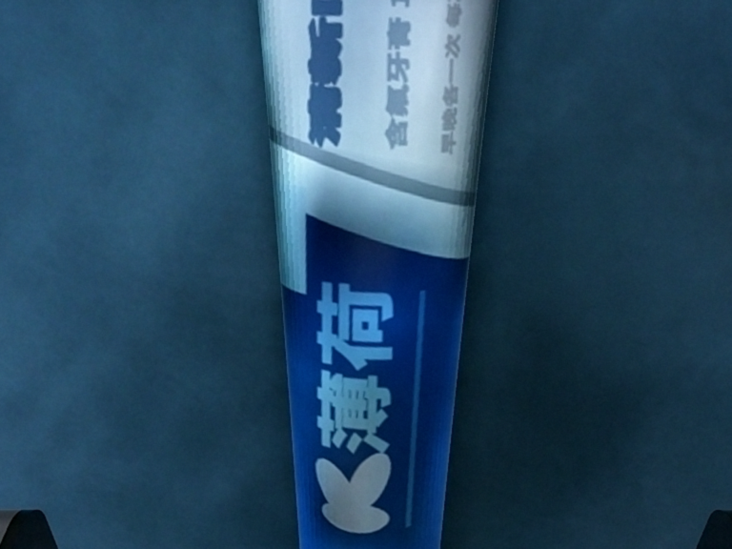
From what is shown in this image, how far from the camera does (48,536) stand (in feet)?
0.323

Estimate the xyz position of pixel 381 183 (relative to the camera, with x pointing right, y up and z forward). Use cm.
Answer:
(0.3, 1.8, 14.7)

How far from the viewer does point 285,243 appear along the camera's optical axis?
0.518 ft

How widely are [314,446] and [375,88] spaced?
7.7 cm

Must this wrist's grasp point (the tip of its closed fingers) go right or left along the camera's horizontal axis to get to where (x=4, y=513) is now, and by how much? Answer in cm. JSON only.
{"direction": "left", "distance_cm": 4.6}

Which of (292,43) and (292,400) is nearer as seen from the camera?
(292,43)

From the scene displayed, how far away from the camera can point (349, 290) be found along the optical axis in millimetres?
153

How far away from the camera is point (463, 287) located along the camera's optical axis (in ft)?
0.524

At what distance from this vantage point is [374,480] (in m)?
0.162

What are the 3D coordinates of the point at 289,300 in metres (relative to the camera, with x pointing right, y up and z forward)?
(-0.016, -0.006, 0.161)

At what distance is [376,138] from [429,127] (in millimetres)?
10

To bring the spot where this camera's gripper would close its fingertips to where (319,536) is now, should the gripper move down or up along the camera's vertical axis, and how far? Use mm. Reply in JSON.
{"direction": "down", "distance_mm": 26}

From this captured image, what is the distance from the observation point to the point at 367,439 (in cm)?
16.0

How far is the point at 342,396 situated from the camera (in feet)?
0.519

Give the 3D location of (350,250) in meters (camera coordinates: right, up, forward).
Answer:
(-0.003, 0.005, 0.151)

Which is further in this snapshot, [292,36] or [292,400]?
[292,400]

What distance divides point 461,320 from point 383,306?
20 millimetres

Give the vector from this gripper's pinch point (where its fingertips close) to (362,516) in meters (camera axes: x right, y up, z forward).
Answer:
(-0.002, -0.019, 0.059)

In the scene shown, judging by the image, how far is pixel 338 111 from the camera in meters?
0.146

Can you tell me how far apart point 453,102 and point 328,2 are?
30 millimetres

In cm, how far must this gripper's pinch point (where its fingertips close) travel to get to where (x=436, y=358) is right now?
5.7

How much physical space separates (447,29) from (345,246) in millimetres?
46

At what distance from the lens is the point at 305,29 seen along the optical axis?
0.145 m
